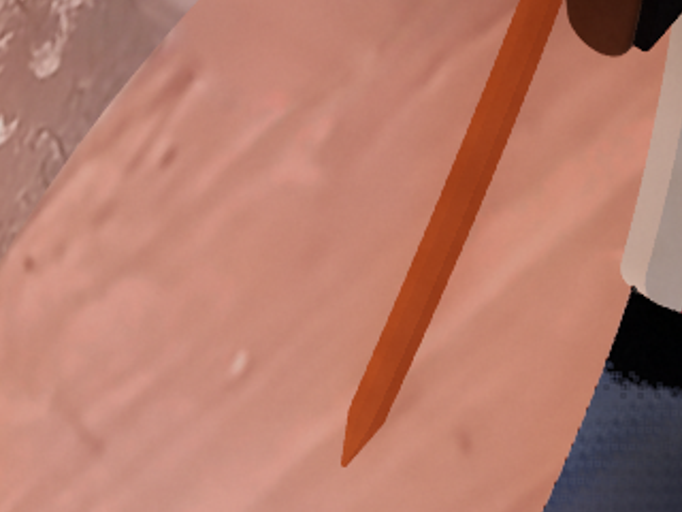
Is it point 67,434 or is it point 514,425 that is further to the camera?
point 67,434

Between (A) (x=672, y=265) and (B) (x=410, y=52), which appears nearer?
(A) (x=672, y=265)

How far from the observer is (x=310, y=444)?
0.527 ft

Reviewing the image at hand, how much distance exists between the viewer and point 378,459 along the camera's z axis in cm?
15.7

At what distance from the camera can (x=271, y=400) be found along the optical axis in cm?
16.1

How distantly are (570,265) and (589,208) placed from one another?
1.6 centimetres

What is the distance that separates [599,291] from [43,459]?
19.5cm

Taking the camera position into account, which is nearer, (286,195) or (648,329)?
(648,329)

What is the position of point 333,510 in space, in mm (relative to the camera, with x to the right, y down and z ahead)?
(-3, 77, 162)

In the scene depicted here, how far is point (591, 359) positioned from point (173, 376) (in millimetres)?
121

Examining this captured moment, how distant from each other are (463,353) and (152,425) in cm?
10.0

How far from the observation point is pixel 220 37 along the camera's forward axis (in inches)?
5.96

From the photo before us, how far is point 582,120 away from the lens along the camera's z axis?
0.444 feet

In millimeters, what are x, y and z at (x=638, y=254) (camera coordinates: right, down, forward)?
(61, 0, 106)

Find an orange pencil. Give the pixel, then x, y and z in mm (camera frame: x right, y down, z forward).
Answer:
(437, 246), at (24, -2, 139)

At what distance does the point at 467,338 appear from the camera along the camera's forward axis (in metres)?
0.148

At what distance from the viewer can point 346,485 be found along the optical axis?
6.30 inches

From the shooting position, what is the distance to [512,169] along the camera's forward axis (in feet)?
0.462
